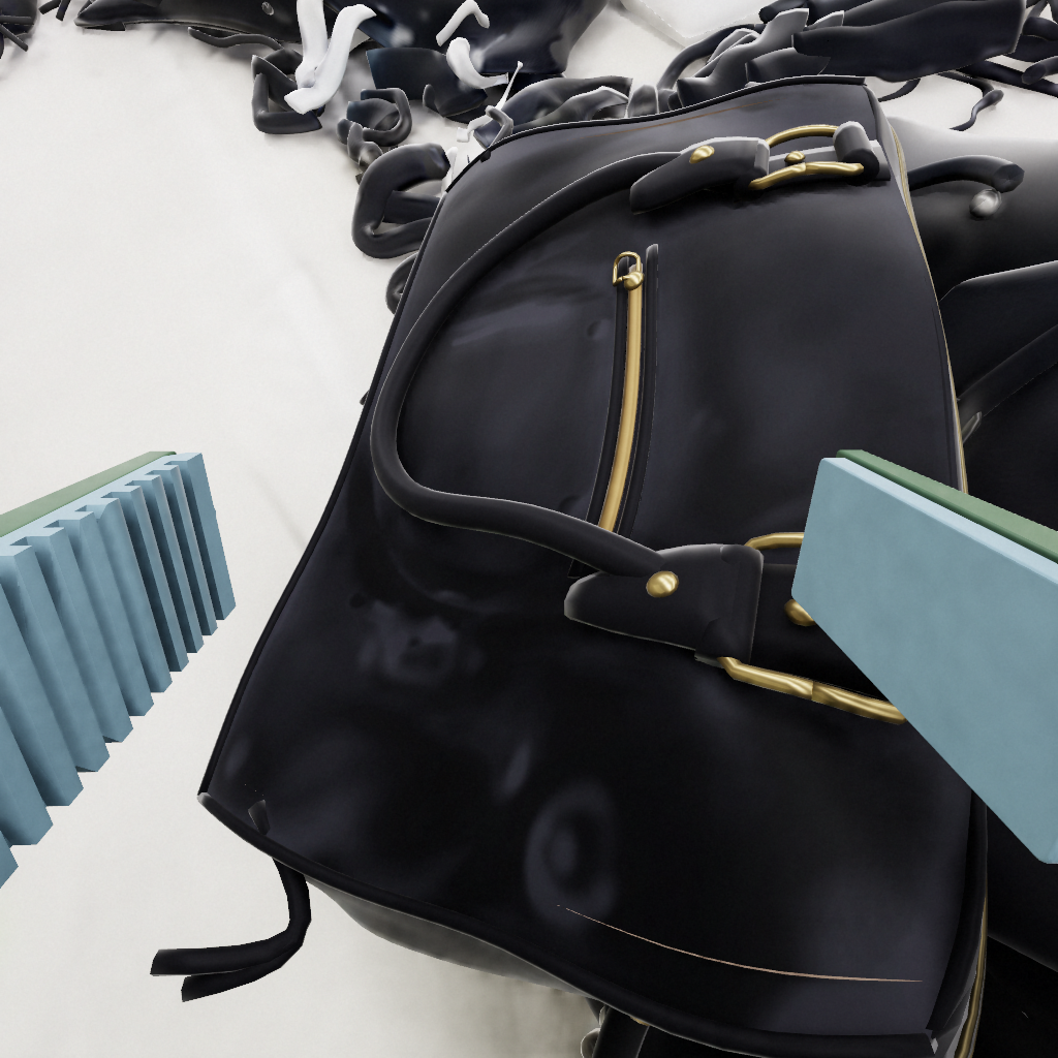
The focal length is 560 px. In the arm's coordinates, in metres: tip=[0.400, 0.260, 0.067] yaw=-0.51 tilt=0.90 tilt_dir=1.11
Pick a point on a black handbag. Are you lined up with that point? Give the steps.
Black handbag: pixel (541, 790)
Going straight down, the gripper lands at: (530, 669)
Gap right in the image ≈ 0.002 m
Gap up in the image ≈ -0.031 m
Image right, in the arm's axes = (cos(yaw), sin(yaw)) = (cos(-0.51), sin(-0.51)) = (0.873, -0.488)
Image up, in the arm's axes = (-sin(yaw), cos(yaw)) = (0.488, 0.873)
Move = gap right · image right + gap up · image up = 0.002 · (0.873, -0.488) + (-0.031) · (0.488, 0.873) = (-0.013, -0.028) m
Goal = tip + move = (0.400, 0.260) + (-0.013, -0.028) = (0.387, 0.232) m
Distance to move = √((-0.013)² + (-0.028)²) = 0.031 m
Lined up (within 0.02 m)? 0.031 ≥ 0.02, so no
